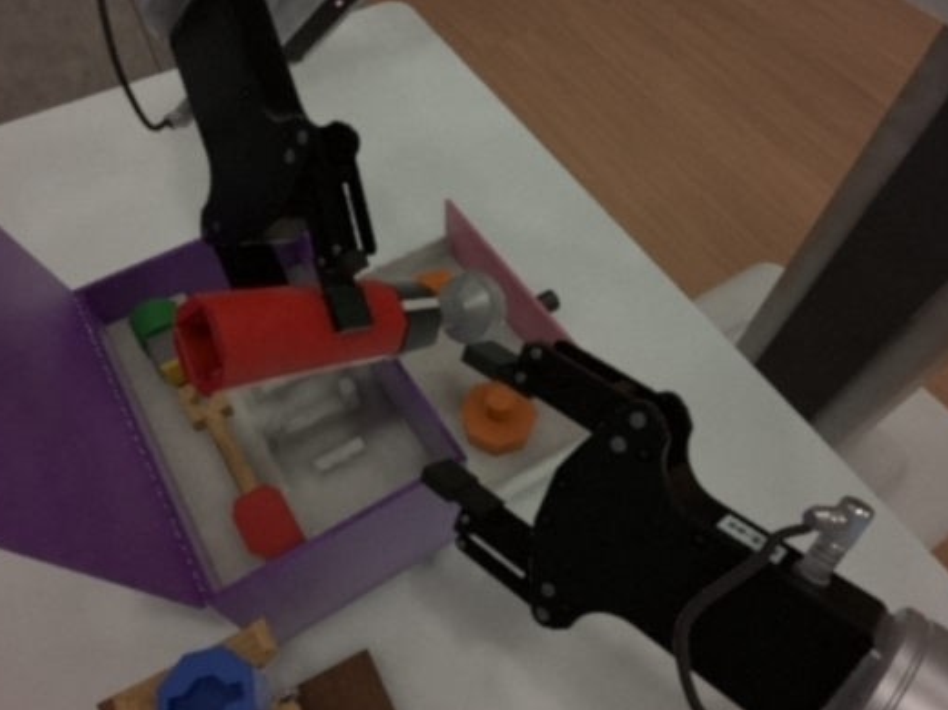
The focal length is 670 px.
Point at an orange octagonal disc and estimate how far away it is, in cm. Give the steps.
Location: (510, 430)
Edge pixels: (464, 401), (528, 438)
Apparent size = sqrt((528 - 464)**2 + (438 - 401)**2) = 74 px
Actual size ~ 5.1 cm
Depth = focal length * actual size / apparent size = 670 * 5.1 / 74 = 46.2 cm
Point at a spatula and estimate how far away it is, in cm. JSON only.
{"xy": [266, 530], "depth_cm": 34.6}
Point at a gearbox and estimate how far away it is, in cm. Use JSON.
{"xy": [231, 692], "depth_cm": 24.4}
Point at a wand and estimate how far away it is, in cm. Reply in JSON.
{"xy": [464, 306], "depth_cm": 34.1}
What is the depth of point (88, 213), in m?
0.60
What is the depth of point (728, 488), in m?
0.46
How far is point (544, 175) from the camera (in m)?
0.61
